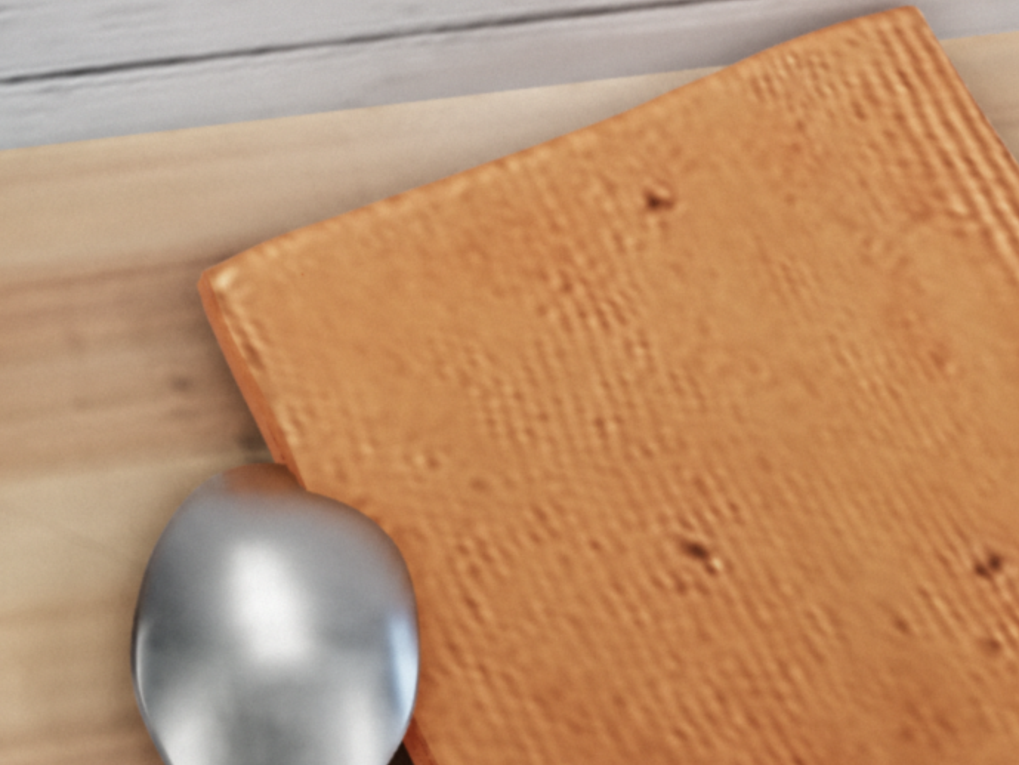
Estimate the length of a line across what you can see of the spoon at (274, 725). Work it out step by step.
Physical span ≈ 2.7 cm
Endpoints: (144, 725), (409, 725)
Apparent span = 409 - 144 = 265 px
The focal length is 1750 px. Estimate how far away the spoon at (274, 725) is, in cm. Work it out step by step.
Distance = focal length * physical span / apparent span = 1750 * 2.7 / 265 = 17.8 cm
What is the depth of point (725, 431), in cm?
20.2
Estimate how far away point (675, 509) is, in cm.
19.8
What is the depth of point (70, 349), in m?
0.217
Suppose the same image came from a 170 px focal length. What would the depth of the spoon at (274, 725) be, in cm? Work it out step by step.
Distance = focal length * physical span / apparent span = 170 * 2.7 / 265 = 1.7 cm
